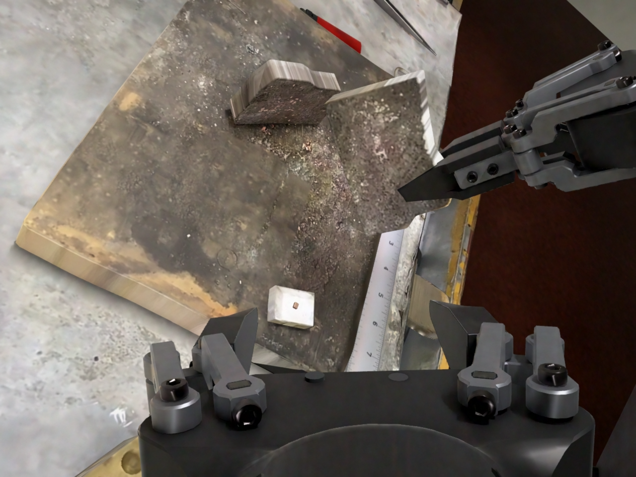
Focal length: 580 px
The separation between the fingertips and the small white box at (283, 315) measures one hundred thirty millimetres.
The separation between the fingertips and the spot at (288, 50) measures two hundred ninety-seven millimetres.
Lining up the fingers on the spot at (65, 256) means moving them one hundred forty-nine millimetres to the left and four millimetres up.
Judging by eye, the spot at (166, 305) is three hundred forty-one millimetres from the camera.
Counting only the direction the gripper points, the spot at (65, 256) is ahead of the jaw tips by eighty-six millimetres.
